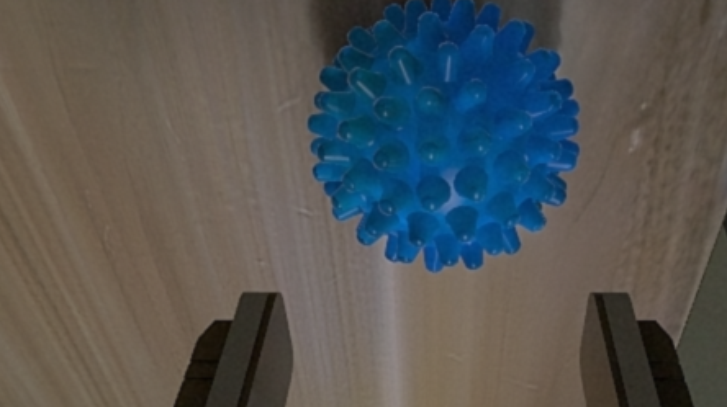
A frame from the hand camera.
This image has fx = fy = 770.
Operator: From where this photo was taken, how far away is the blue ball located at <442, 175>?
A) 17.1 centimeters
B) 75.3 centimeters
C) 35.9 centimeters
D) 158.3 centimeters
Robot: A)
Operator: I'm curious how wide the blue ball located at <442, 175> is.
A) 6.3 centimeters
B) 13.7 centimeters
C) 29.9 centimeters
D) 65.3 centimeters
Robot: A)
